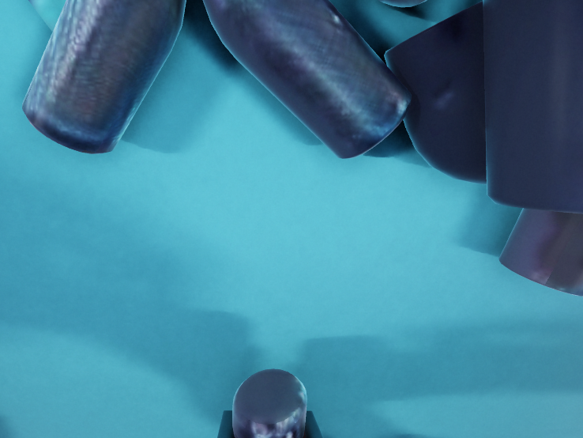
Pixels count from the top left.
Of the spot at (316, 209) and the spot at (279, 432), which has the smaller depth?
spot at (279, 432)
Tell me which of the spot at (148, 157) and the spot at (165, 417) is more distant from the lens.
spot at (165, 417)
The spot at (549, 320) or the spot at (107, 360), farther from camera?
spot at (549, 320)
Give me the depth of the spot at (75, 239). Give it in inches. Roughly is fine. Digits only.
3
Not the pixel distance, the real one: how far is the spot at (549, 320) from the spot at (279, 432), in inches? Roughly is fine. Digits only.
4
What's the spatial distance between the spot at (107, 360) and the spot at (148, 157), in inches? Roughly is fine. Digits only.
3
